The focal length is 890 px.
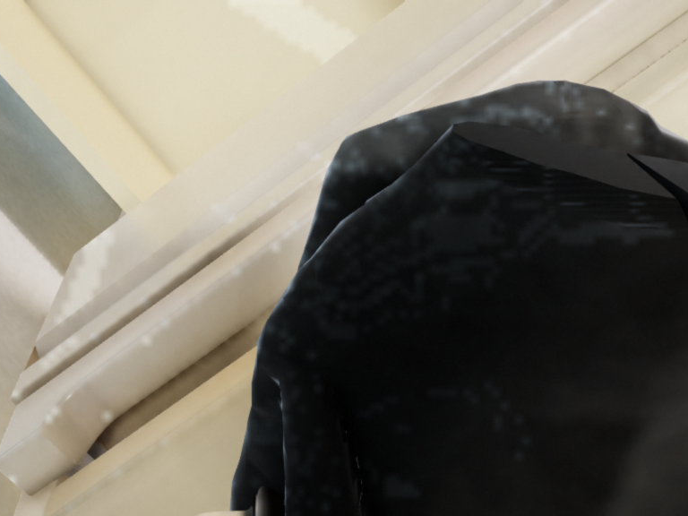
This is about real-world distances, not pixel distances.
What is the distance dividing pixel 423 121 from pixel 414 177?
3.0 centimetres

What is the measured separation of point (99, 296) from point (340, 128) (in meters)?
0.123

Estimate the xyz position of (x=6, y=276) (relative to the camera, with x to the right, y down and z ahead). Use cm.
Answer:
(-22.6, 1.2, 58.8)

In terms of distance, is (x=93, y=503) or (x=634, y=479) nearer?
(x=634, y=479)

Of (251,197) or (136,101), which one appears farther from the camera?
(136,101)

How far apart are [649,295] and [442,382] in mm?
27

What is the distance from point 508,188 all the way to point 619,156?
20 mm

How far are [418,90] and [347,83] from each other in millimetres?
76

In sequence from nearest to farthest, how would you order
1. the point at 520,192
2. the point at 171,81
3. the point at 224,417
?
the point at 520,192
the point at 224,417
the point at 171,81

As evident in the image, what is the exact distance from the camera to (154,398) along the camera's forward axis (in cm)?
31.4

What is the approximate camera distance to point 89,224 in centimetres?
77.6

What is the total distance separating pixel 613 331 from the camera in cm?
10.2

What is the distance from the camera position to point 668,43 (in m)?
0.283

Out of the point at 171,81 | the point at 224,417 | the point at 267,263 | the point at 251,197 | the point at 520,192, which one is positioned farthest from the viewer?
the point at 171,81

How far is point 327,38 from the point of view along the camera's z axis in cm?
55.7

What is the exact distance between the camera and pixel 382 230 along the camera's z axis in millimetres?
110

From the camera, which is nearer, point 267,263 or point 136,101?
point 267,263

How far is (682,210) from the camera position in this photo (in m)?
0.100

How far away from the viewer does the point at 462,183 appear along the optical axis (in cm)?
10.5

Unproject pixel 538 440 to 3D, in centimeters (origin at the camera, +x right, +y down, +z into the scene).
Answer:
(2.4, 2.2, 10.9)

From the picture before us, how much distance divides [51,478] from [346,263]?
0.743 feet

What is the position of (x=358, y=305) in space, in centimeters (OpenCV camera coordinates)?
(0.2, 0.6, 11.1)

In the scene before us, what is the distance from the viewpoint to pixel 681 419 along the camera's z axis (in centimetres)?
11.0
